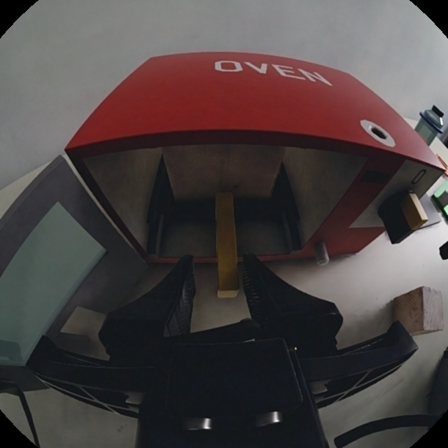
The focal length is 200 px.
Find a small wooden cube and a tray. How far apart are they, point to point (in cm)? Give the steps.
Small wooden cube: pixel (425, 306), depth ≈ 9.5 cm
Tray: pixel (223, 200), depth ≈ 13.7 cm
Offset across the image ≈ 18.7 cm
Depth offset = 13.7 − 9.5 = 4.2 cm
Distance = √(offset across the image² + depth offset²) = √(18.7² + 4.2²) = 19.2 cm
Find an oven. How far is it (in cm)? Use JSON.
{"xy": [327, 184], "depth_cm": 10.3}
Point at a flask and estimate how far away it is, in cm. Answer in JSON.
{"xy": [428, 124], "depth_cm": 19.6}
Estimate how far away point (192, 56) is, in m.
0.119
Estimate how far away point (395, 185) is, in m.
0.079
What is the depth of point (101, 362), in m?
0.056
